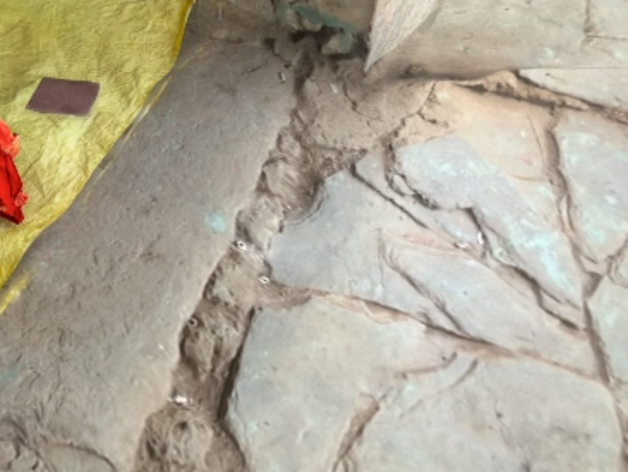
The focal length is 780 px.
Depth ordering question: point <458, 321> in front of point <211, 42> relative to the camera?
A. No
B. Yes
B
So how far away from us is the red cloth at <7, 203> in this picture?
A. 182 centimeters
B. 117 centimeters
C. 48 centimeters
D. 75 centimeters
D
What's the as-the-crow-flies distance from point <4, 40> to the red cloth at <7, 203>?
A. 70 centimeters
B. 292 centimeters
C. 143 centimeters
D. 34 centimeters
D
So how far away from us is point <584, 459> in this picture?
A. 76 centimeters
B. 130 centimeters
A
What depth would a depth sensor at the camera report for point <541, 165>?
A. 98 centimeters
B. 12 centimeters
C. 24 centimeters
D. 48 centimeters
A
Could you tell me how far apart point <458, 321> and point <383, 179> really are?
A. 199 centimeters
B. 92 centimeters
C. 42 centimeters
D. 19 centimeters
D
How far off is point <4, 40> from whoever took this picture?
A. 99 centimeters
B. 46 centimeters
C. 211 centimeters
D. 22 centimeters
A
